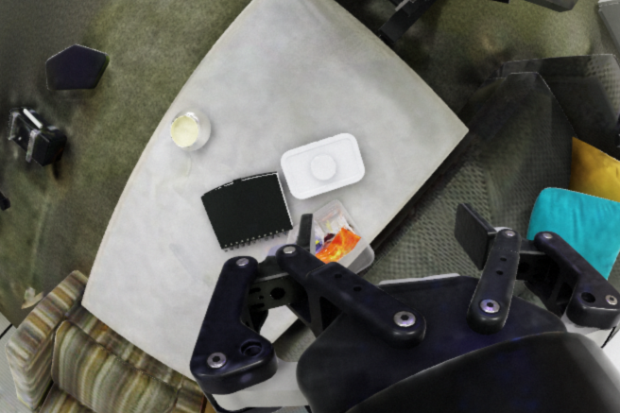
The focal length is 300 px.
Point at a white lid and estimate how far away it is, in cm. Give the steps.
Pixel: (303, 180)
Endpoints: (285, 178), (360, 154)
Size in the image = √((360 − 285)² + (178 − 154)²) = 79 px
Real size ≈ 15.8 cm
Depth = focal length × real size ÷ size in the image = 300 × 15.8 ÷ 79 = 60.0 cm
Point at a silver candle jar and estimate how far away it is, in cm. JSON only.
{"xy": [189, 131], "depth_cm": 53.4}
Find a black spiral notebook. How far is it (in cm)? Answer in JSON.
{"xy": [238, 203], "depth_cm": 61.6}
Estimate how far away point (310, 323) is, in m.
0.107
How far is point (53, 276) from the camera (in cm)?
105.6
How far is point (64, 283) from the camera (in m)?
0.889
